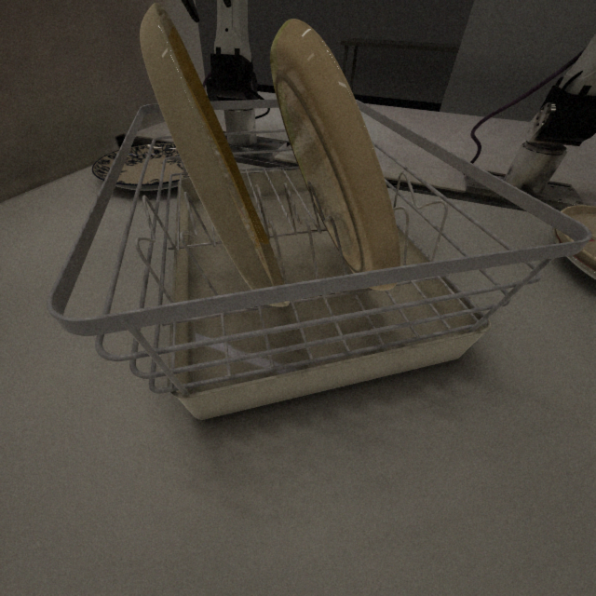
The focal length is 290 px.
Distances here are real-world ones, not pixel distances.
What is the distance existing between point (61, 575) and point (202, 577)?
84mm

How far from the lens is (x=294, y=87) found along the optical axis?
0.18m

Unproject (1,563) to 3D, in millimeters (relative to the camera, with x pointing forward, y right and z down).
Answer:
(176, -180, 161)

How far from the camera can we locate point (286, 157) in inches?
26.12

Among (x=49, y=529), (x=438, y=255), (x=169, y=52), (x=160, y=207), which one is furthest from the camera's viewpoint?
(x=160, y=207)

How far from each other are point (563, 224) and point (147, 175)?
619mm

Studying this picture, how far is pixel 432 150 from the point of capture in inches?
12.13

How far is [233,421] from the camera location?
24.1 centimetres

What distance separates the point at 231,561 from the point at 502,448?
21.5 centimetres

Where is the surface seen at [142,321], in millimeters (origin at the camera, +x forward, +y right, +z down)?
(129, -69, 11)

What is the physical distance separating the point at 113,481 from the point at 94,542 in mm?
33

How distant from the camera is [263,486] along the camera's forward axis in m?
0.21

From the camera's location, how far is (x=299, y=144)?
25.0 centimetres

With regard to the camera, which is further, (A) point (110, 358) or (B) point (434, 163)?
(B) point (434, 163)

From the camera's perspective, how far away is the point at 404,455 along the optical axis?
0.742 ft

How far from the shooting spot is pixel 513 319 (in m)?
0.33

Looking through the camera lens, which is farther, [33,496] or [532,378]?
[532,378]

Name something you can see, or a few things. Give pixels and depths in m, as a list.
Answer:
- beige plate [303, 93]: 0.168 m
